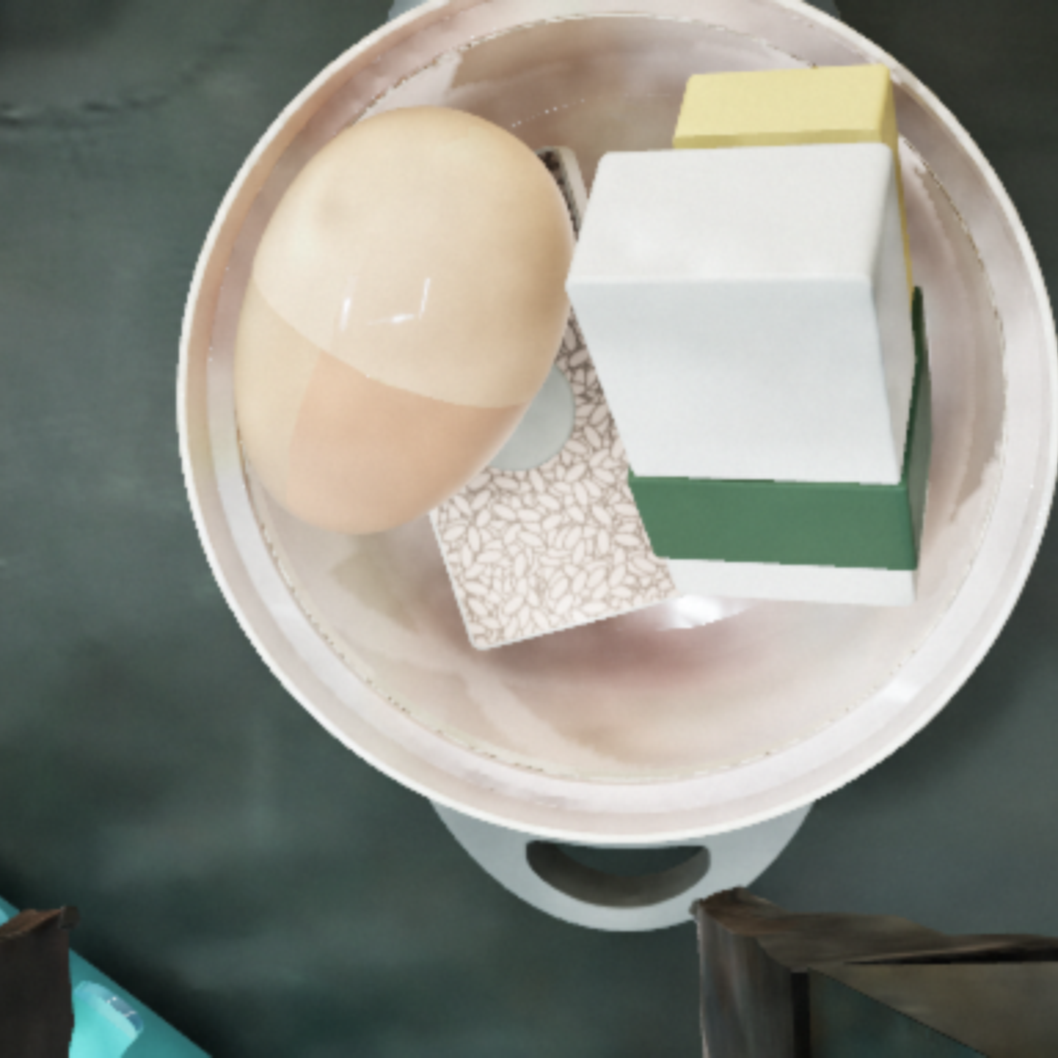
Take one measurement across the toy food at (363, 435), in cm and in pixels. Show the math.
Physical size ≈ 3.4 cm
Edge pixels: (234, 377), (468, 482)
Apparent size = sqrt((468 - 234)^2 + (482 - 377)^2) = 256 px
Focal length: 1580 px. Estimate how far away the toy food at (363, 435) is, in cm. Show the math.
Depth = focal length * physical size / apparent size = 1580 * 3.4 / 256 = 21.0 cm
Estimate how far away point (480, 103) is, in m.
0.25
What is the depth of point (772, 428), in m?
0.20
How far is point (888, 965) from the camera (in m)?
0.09
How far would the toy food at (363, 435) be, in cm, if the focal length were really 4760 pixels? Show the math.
Depth = focal length * physical size / apparent size = 4760 * 3.4 / 256 = 63.2 cm
